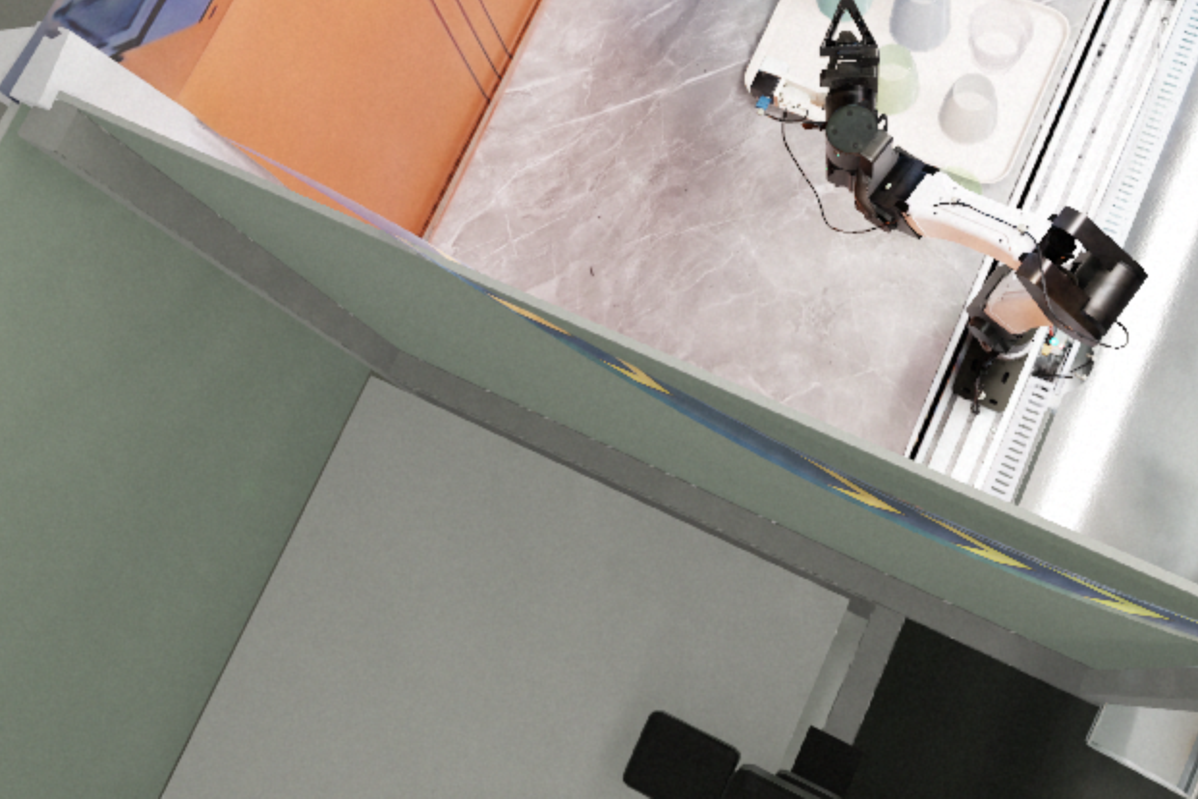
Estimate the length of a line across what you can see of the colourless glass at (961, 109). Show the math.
Actual span ≈ 7.5 cm
Opposite edges: (939, 109), (997, 109)
Apparent span = 997 - 939 = 58 px
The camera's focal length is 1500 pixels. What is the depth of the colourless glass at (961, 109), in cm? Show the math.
Distance from the camera = focal length × actual span / apparent span = 1500 × 7.5 / 58 = 194.0 cm
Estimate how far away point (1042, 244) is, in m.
1.56
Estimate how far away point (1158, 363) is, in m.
1.90
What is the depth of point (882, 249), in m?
2.01
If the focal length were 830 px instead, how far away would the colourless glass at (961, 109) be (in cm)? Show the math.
Distance from the camera = focal length × actual span / apparent span = 830 × 7.5 / 58 = 107.3 cm
